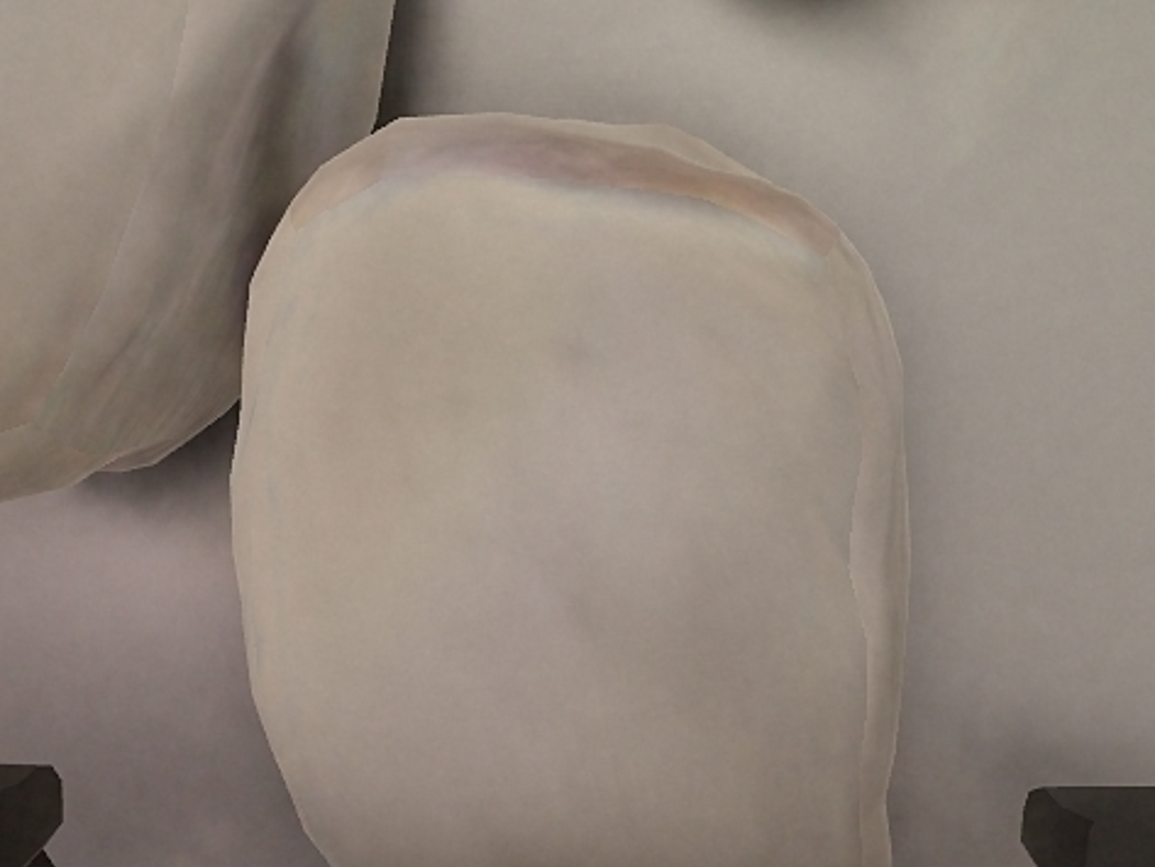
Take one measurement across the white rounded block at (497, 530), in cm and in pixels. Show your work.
Physical size ≈ 6.4 cm
Edges: (232, 513), (910, 558)
Size in the image = √((910 − 232)² + (558 − 513)²) = 679 px
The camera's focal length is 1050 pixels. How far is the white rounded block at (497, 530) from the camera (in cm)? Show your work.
Depth = focal length × physical size / size in the image = 1050 × 6.4 / 679 = 9.9 cm
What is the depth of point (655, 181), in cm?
9.7
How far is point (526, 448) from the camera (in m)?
0.103
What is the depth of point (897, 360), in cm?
10.1
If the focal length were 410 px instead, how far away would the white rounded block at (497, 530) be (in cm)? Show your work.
Depth = focal length × physical size / size in the image = 410 × 6.4 / 679 = 3.9 cm
